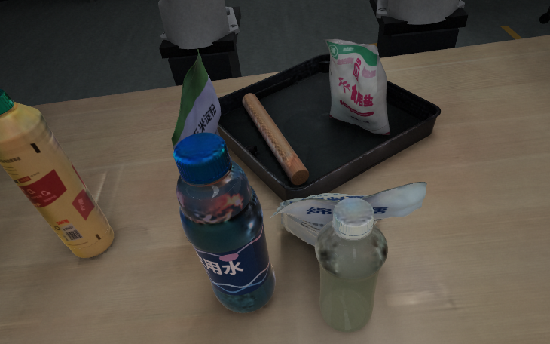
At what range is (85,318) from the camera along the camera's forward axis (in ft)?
1.375

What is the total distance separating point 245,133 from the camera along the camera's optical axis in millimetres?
652

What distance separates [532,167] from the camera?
20.96 inches

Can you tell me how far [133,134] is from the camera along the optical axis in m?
0.695

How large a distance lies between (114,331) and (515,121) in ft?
2.089

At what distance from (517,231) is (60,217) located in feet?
1.749

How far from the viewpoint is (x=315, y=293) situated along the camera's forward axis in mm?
416

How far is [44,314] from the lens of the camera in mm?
429

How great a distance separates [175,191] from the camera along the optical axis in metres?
0.569

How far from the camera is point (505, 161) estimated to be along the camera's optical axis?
54.5cm

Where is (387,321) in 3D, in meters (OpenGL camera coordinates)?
(0.116, -0.155, -0.383)

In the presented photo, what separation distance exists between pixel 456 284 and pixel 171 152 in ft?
1.524

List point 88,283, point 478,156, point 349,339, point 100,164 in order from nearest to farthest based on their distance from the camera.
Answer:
1. point 349,339
2. point 88,283
3. point 478,156
4. point 100,164

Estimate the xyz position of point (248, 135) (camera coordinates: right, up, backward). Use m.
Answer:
(-0.045, 0.058, -0.647)

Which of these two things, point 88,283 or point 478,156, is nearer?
point 88,283

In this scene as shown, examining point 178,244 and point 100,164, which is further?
point 100,164

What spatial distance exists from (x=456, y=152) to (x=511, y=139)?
3.32 inches
